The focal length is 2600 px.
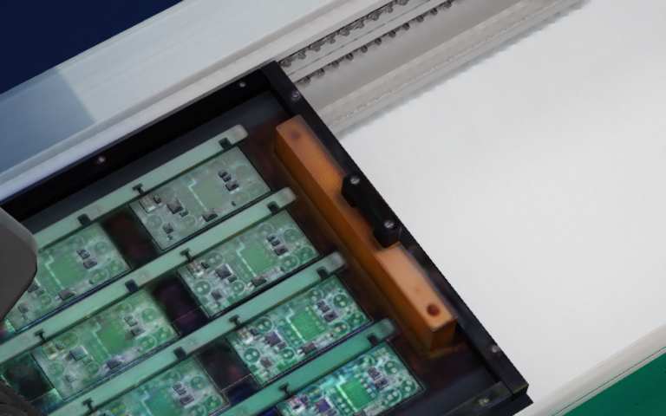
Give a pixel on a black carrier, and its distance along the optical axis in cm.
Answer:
[406, 303], 128.9 cm

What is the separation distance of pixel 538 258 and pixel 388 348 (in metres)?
0.181

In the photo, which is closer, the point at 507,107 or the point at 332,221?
the point at 332,221

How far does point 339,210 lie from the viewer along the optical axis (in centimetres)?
130.7

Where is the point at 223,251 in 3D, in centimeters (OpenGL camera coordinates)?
(-5.6, -2.2, -131.7)

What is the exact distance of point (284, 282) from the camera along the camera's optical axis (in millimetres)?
1306

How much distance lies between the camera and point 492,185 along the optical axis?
1.470 metres

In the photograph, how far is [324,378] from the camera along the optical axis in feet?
4.215

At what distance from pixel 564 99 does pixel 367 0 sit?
166 mm

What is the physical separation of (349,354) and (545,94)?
11.04 inches

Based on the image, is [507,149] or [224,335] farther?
[507,149]

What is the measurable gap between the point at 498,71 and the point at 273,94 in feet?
0.634

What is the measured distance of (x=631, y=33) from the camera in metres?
1.529

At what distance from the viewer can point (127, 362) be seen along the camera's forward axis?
1.282 metres

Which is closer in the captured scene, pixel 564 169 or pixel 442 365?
pixel 442 365

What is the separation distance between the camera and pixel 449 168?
147.4cm

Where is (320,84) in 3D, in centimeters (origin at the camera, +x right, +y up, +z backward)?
(-0.7, 6.8, -142.9)

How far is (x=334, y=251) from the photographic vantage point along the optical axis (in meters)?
1.321
